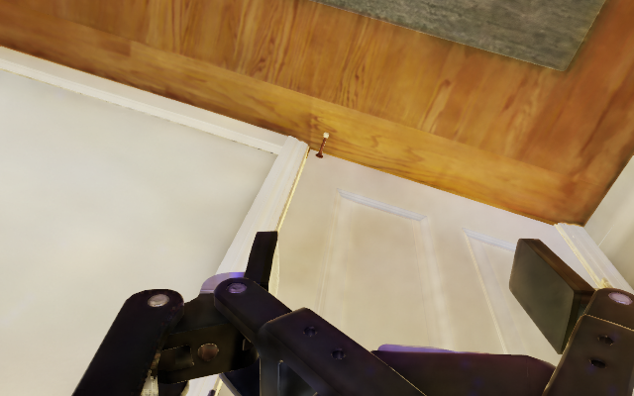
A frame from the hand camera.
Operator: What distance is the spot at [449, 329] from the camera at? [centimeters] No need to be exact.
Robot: 80
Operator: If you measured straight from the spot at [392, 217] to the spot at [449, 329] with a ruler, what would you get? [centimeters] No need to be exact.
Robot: 37
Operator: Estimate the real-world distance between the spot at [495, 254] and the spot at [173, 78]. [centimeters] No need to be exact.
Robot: 103
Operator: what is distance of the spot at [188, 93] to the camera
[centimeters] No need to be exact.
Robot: 132
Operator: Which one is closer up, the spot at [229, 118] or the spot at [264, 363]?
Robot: spot at [264, 363]
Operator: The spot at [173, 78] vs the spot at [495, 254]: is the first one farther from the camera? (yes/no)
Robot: yes
